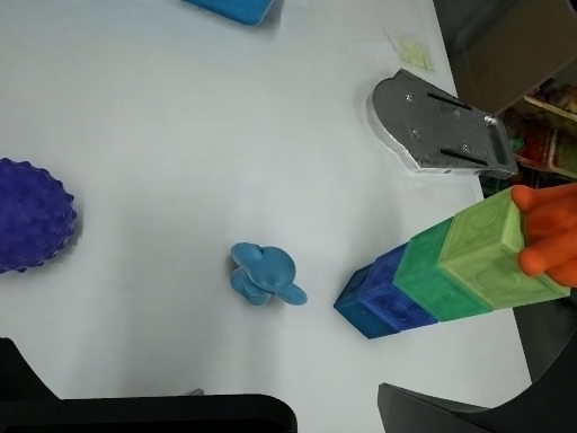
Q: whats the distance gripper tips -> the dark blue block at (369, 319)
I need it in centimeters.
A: 22.9 centimeters.
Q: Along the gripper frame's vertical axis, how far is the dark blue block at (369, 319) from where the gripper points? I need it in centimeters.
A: Down 11.2 centimeters.
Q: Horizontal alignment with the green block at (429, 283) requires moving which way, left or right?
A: Right.
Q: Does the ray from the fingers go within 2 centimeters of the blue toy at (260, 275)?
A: Nope.
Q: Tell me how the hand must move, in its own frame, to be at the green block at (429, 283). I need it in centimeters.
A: Right 10.9 centimeters; down 2.7 centimeters; forward 12.0 centimeters.
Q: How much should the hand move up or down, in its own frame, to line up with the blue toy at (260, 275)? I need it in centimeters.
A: Down 2.9 centimeters.
